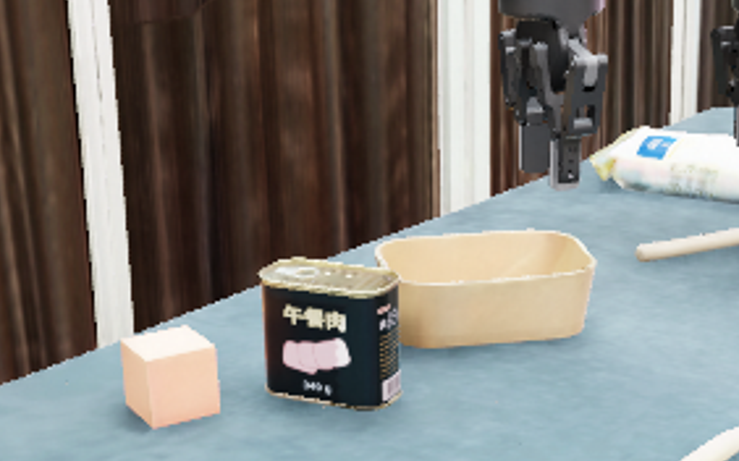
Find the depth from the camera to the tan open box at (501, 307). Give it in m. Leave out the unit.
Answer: 1.112
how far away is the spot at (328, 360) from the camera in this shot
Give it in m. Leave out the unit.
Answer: 1.012
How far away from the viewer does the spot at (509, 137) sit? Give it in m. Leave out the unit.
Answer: 1.582
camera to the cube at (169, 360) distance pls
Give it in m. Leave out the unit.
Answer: 0.987
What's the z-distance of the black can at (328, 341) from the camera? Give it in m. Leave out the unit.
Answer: 1.008
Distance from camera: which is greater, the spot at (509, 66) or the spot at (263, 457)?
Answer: spot at (509, 66)
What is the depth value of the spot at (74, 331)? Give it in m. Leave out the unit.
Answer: 1.238
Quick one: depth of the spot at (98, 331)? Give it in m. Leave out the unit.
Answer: 1.261
